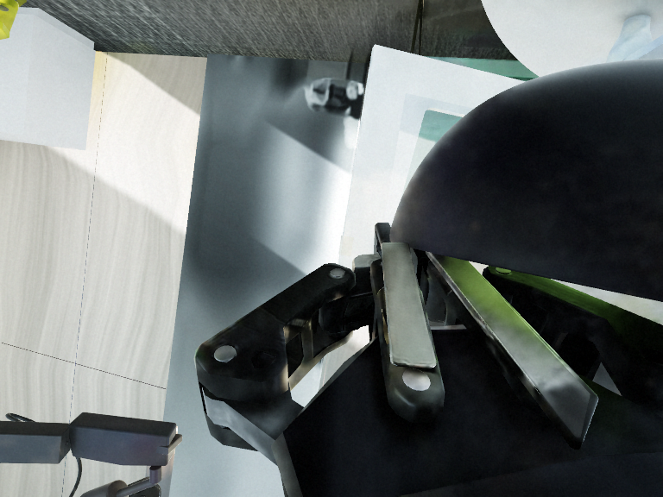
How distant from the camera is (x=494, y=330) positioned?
3.20 inches

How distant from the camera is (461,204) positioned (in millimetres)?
105

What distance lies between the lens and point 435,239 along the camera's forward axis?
111 millimetres

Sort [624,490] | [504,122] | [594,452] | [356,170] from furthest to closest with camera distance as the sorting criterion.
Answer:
[356,170] → [504,122] → [594,452] → [624,490]

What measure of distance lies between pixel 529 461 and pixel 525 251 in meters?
0.047

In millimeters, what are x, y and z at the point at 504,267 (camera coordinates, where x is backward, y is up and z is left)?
(-92, -5, -45)

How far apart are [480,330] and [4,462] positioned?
1.838 feet

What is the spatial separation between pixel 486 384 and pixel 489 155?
0.064m

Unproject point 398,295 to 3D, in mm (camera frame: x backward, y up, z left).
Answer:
(-94, -12, -18)

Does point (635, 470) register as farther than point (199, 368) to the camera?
No

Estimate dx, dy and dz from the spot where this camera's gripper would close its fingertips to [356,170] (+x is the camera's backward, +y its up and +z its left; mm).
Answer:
(-230, 84, 1)

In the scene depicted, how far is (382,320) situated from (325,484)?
40mm

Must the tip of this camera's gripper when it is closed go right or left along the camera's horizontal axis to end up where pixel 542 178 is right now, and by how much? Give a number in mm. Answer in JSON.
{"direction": "right", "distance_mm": 25}

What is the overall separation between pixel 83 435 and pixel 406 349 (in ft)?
1.692

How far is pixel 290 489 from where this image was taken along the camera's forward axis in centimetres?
6.4

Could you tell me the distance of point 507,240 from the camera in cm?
9.2

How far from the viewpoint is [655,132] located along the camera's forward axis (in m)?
0.081

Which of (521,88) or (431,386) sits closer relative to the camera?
(431,386)

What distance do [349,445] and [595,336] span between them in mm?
78

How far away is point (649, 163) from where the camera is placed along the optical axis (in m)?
0.079

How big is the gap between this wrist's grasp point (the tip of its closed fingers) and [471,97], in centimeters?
32.6

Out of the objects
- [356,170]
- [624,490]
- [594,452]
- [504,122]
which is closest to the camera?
[624,490]

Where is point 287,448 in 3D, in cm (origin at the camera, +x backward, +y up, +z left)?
(-6.7, -3.8, 0.8)

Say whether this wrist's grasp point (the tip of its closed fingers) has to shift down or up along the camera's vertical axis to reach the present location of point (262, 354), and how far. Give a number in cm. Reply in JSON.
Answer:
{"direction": "down", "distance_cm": 2.9}

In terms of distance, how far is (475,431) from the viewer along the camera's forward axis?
0.229ft

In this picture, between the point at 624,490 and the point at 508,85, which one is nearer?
the point at 624,490

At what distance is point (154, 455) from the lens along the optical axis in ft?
1.438
